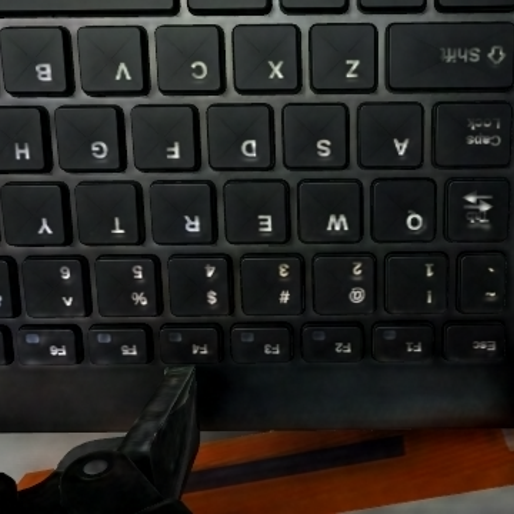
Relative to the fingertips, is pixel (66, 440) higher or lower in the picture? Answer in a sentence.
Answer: In the picture, pixel (66, 440) appears lower than the fingertips.
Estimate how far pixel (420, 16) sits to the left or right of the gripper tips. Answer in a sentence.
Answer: I'd say 1.3 centimeters right.
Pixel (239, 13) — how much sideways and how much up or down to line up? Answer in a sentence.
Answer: That's 3.1 centimeters left and 9.5 centimeters up.
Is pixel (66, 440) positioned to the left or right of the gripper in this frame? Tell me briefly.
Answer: My answer: left.
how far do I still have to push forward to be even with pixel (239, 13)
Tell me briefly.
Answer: Still 0.6 centimeters.
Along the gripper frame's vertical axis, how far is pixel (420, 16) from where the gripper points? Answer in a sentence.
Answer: Shift 9.4 centimeters up.
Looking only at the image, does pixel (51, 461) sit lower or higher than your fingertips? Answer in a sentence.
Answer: Pixel (51, 461) is lower in the image.
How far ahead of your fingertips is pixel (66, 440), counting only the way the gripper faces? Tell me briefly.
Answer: Approx. 1.7 centimeters.
